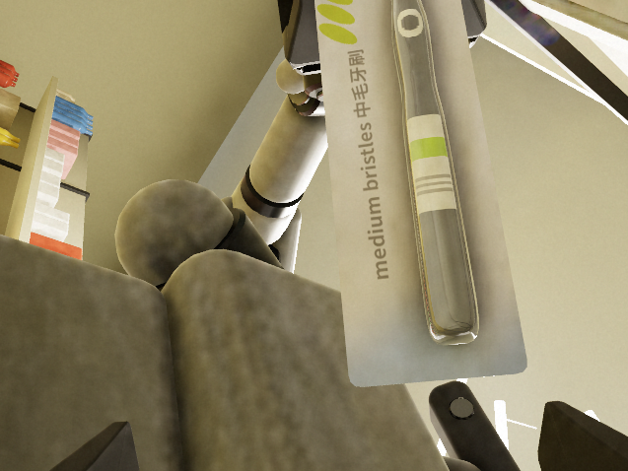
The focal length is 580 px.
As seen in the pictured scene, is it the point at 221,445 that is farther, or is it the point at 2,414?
the point at 221,445

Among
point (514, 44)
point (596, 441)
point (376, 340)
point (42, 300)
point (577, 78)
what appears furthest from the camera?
point (514, 44)

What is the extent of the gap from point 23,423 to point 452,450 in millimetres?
309

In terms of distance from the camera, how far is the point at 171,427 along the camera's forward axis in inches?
8.97

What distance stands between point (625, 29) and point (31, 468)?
0.666 meters

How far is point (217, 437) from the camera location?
0.216 m

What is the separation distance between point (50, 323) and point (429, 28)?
0.612 feet

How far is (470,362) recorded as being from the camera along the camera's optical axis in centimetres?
18.0

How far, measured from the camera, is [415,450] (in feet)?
0.847

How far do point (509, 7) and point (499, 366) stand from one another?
29.21 inches

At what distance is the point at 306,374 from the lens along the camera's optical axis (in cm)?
25.4

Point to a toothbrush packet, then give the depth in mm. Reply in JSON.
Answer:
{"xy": [400, 110], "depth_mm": 208}

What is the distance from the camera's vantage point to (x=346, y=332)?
0.189 meters

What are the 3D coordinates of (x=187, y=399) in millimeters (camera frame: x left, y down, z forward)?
(52, 67, 238)

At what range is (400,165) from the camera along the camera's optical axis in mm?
202

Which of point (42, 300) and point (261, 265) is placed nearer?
point (42, 300)

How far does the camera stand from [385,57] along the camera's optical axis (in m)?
0.215

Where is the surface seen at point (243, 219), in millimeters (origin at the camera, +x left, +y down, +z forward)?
(48, -11, 389)
